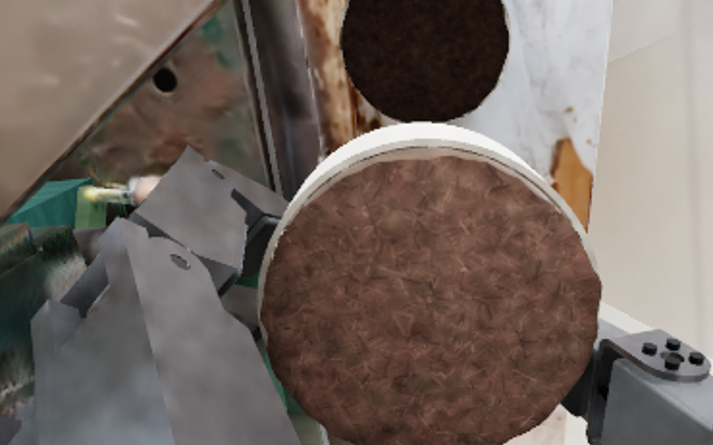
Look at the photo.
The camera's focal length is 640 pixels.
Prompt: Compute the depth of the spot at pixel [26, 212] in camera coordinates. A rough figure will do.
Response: approximately 36cm

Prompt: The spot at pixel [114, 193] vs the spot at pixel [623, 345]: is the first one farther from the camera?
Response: yes

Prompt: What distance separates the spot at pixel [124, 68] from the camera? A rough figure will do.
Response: approximately 19cm

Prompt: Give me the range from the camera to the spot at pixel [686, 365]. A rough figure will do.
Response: approximately 16cm

